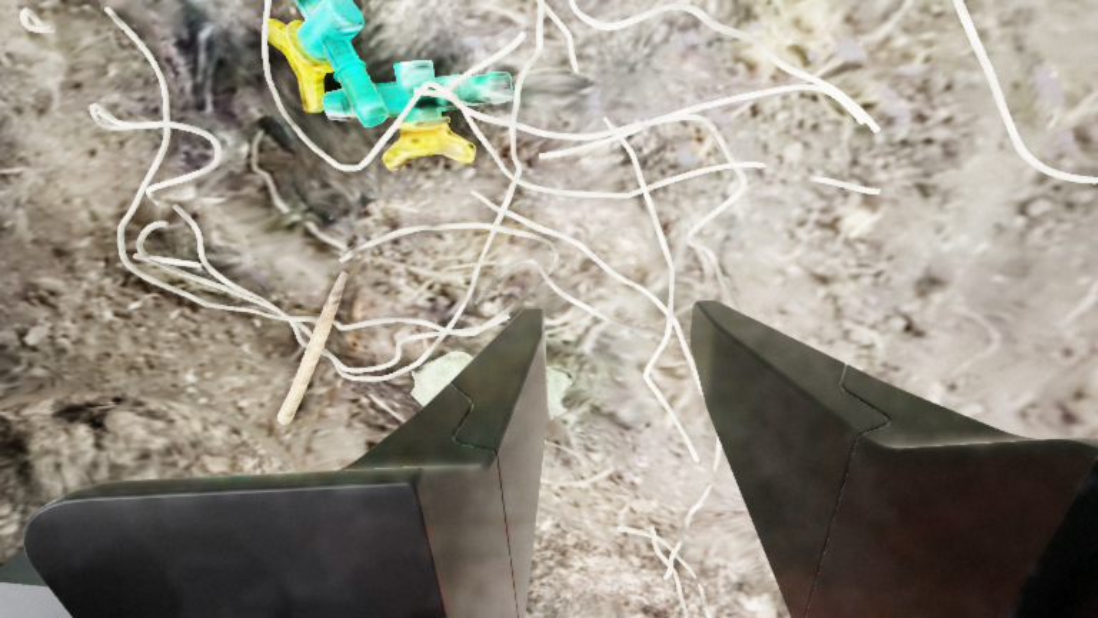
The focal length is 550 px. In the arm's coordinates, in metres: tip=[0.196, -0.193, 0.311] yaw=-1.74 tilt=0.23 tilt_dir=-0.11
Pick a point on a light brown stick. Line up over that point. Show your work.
Light brown stick: pixel (283, 415)
Where the gripper would land: (576, 214)
Gap right in the picture ~ -0.193 m
Gap up in the picture ~ -0.116 m
Picture right, in the arm's axes = (cos(yaw), sin(yaw)) = (cos(-1.74), sin(-1.74)) = (-0.168, -0.986)
Picture up, in the arm's axes = (-sin(yaw), cos(yaw)) = (0.986, -0.168)
Move = gap right * picture right + gap up * picture up = -0.193 * (-0.168, -0.986) + (-0.116) * (0.986, -0.168) = (-0.082, 0.210) m
Goal = tip + move = (0.196, -0.193) + (-0.082, 0.210) = (0.114, 0.017) m
Length of the move = sqrt((-0.082)**2 + 0.210**2) = 0.225 m
Already lined up (within 0.02 m)? 0.225 >= 0.02, so no
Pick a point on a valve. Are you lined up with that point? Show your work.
Valve: pixel (332, 35)
Where the gripper would land: (576, 214)
Gap right in the picture ~ -0.117 m
Gap up in the picture ~ 0.097 m
Picture right, in the arm's axes = (cos(yaw), sin(yaw)) = (cos(-1.74), sin(-1.74)) = (-0.168, -0.986)
Picture up, in the arm's axes = (-sin(yaw), cos(yaw)) = (0.986, -0.168)
Move = gap right * picture right + gap up * picture up = -0.117 * (-0.168, -0.986) + 0.097 * (0.986, -0.168) = (0.115, 0.099) m
Goal = tip + move = (0.196, -0.193) + (0.115, 0.099) = (0.311, -0.094) m
Length of the move = sqrt(0.115**2 + 0.099**2) = 0.152 m
Lined up (within 0.02 m)? 0.152 >= 0.02, so no
